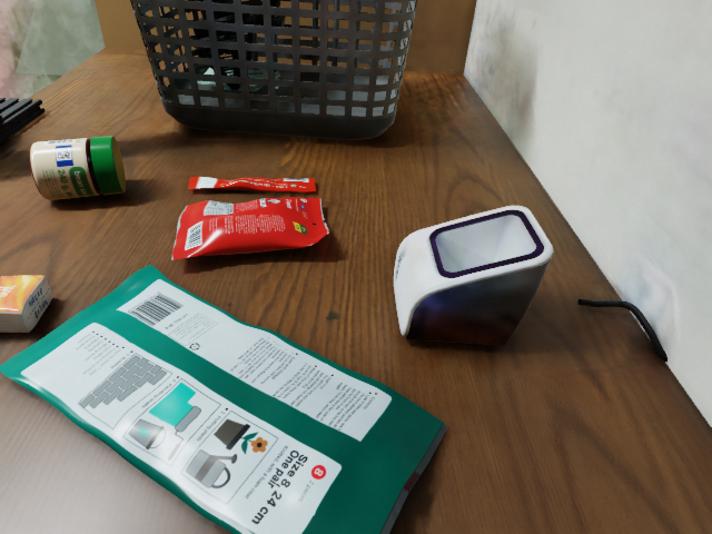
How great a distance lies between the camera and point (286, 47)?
0.655 m

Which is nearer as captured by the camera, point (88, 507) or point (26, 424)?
point (88, 507)

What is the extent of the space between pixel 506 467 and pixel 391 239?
0.909 ft

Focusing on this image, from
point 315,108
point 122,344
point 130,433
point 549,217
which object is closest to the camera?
point 130,433

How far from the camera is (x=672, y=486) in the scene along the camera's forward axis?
0.326 metres

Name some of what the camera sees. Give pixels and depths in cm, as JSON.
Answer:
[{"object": "barcode scanner", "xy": [502, 270], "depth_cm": 37.3}, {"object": "red bag", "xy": [255, 229], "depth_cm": 49.3}, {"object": "red stick sachet", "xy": [273, 185], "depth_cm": 61.2}, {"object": "green-lidded jar", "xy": [72, 161], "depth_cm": 53.7}, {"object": "grey plastic basket", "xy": [306, 87], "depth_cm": 68.9}]

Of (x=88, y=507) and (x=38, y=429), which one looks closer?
(x=88, y=507)

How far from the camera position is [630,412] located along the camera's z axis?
373 millimetres

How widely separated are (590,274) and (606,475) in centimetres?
23.8

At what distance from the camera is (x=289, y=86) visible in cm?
69.0

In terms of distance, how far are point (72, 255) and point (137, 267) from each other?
70 mm

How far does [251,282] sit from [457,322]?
0.198 m

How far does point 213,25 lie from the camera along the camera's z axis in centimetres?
64.0

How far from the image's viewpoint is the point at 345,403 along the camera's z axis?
0.348 metres

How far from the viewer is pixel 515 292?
0.382m

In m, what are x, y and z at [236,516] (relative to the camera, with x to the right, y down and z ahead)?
(-0.068, 0.142, 0.282)

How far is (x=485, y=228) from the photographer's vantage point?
43.4 centimetres

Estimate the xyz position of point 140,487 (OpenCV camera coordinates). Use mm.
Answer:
(-132, 135, 305)
